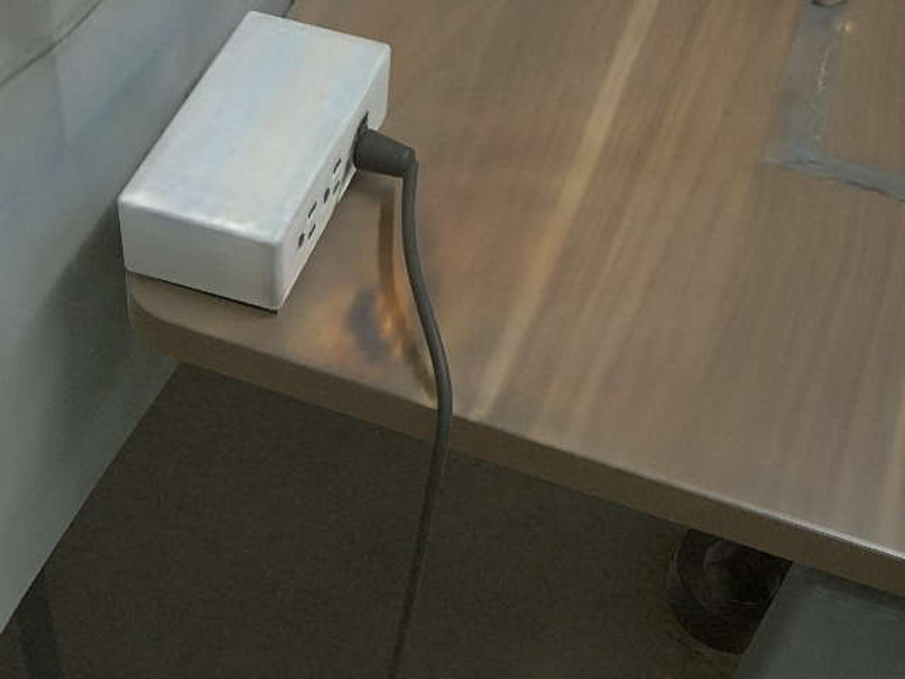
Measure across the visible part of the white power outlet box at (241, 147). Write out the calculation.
Real span ≈ 8.1 cm
Edges: (177, 113), (339, 201)
Span in pixels = sqrt((339 - 177)^2 + (201 - 113)^2) = 184 px
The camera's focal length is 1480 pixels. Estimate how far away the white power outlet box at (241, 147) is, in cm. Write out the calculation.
Depth = focal length * real span / span in pixels = 1480 * 8.1 / 184 = 65.2 cm
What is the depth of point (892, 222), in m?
0.718
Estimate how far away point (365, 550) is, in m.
1.585
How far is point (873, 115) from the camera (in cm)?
77.0
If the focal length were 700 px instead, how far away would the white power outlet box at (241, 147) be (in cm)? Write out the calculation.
Depth = focal length * real span / span in pixels = 700 * 8.1 / 184 = 30.8 cm
